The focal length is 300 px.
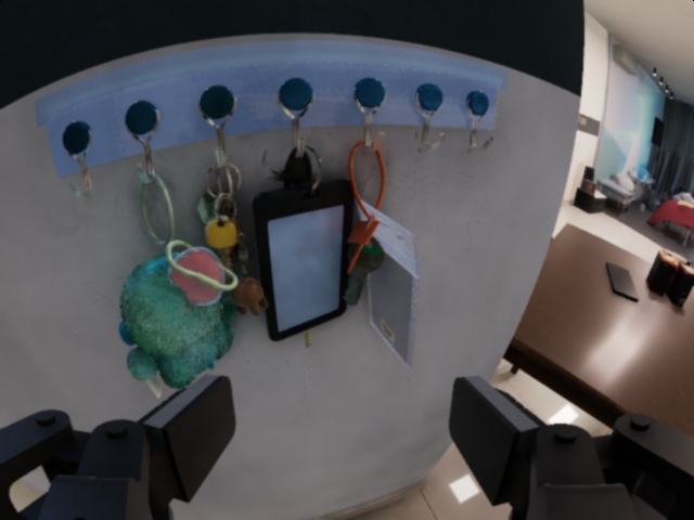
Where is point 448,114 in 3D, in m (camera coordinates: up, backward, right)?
(0.104, -0.186, 0.072)

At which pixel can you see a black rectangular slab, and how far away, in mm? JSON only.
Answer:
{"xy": [622, 287], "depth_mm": 508}

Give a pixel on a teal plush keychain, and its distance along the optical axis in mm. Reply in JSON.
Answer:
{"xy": [179, 287], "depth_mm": 137}

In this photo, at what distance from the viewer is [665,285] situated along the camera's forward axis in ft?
1.515

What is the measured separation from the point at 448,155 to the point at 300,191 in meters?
0.116

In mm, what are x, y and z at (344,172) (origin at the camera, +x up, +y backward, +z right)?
(56, -186, -2)

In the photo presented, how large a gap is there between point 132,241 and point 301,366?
0.180m

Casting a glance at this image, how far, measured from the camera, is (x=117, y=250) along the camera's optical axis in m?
0.155

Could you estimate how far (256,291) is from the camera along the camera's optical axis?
6.67 inches

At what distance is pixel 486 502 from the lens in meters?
0.699

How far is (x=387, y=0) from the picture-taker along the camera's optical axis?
5.28 inches

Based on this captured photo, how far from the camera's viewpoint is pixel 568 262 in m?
0.629

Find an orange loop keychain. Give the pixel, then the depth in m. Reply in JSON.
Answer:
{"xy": [392, 280], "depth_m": 0.195}

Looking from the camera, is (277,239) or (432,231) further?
(432,231)

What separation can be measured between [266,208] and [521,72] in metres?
0.232

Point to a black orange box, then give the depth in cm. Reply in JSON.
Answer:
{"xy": [662, 270], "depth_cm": 46.3}

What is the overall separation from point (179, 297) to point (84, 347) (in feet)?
0.487

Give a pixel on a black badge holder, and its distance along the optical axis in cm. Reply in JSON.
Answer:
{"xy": [310, 225], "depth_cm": 18.1}

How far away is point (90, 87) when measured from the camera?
0.102 metres

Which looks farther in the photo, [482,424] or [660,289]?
[660,289]

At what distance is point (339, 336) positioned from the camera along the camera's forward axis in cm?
25.8

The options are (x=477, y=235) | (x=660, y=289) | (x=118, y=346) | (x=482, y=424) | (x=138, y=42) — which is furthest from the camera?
(x=660, y=289)
